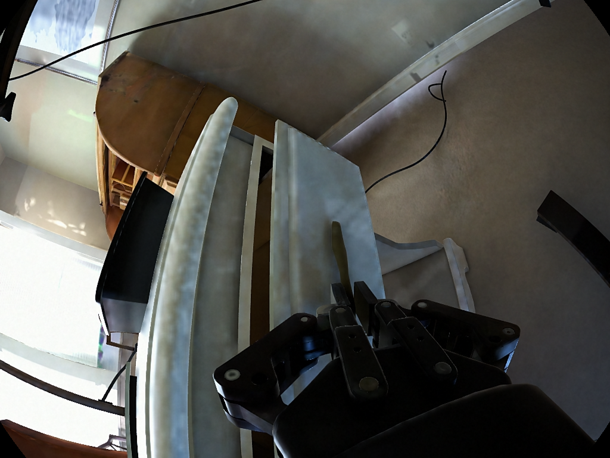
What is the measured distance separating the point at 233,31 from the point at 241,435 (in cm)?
113.1

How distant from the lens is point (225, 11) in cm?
65.2

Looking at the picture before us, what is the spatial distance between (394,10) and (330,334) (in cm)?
106.9

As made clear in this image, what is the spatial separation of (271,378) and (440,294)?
582 millimetres

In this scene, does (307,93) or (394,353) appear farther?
(307,93)

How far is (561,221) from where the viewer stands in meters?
0.366

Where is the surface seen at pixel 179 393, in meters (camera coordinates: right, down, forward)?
(-0.067, 0.087, 0.100)

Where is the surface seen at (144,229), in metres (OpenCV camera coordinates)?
(-0.171, 0.000, 0.227)

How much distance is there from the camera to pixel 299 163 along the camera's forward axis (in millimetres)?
224

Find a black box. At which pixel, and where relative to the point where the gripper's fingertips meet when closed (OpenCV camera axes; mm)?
(123, 289), offset (-194, 9, 15)

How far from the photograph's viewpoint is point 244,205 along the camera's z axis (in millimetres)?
237

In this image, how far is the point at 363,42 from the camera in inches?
30.84

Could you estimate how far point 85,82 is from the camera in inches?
30.48

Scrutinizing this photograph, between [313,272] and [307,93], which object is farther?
[307,93]

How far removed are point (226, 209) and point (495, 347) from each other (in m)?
0.221

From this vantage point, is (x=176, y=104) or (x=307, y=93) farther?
(x=307, y=93)

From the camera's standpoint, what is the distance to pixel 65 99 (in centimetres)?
81.7

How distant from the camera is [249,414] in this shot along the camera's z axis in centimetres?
6.6
